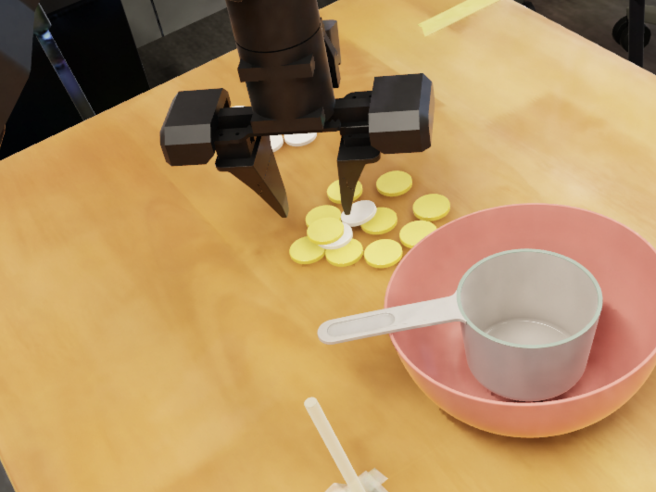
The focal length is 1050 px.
### What distance is the stick at (313, 405) from the camera at? No need to be exact. Answer in a sentence.
The distance between the camera and the stick at (313, 405) comes out to 56 cm.

### Are the camera and the grey pot at (537, 353) more than 30 cm apart?
Yes

### How far do you reckon the stick at (313, 405) is from the yellow coin at (330, 232)? No need to be exact. Answer in a sentence.
The 3D distance between the stick at (313, 405) and the yellow coin at (330, 232) comes to 26 cm.

### How far does the spot at pixel (377, 203) sit from the grey pot at (537, 353)? No need to be exact. Reply in plain English.
Straight-line distance, the grey pot at (537, 353) to the spot at pixel (377, 203): 25 cm.

### Is the yellow coin at (330, 232) nearer than 60 cm to the camera or not?
No

